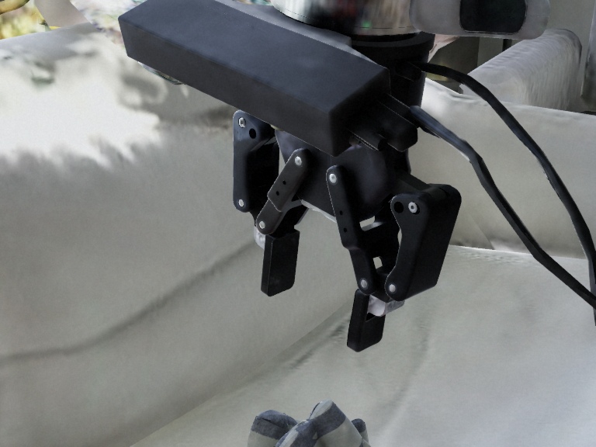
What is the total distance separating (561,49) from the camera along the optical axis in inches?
83.06

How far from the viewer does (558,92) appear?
211.9cm

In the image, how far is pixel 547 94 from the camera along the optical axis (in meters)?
2.031

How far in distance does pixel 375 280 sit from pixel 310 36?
5.60 inches

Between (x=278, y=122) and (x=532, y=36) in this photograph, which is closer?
(x=278, y=122)

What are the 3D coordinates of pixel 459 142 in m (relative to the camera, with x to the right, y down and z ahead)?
(0.058, -0.029, 0.378)

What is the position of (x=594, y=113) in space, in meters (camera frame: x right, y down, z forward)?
(0.647, -0.240, 2.288)

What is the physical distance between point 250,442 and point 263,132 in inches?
14.14

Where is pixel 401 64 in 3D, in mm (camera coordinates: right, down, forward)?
(48, -74, 486)

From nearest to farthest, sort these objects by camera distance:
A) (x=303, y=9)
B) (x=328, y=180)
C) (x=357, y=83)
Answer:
(x=357, y=83) → (x=303, y=9) → (x=328, y=180)

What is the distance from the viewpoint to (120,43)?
853mm

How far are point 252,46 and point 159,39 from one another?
1.85 inches

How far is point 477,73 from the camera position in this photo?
180.2 centimetres

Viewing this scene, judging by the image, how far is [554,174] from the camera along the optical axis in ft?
1.352

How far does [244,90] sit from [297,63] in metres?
0.026

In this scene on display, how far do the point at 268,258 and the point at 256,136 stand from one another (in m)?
0.071

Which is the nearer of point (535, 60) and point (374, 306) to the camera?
point (374, 306)

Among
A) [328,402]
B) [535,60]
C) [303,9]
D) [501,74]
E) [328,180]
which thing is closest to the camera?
[303,9]

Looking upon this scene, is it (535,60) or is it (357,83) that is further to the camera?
(535,60)

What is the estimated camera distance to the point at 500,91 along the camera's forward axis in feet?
5.833

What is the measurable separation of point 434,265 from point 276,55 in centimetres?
14.9

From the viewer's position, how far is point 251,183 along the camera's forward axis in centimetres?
60.2

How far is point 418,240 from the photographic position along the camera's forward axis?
1.645 feet
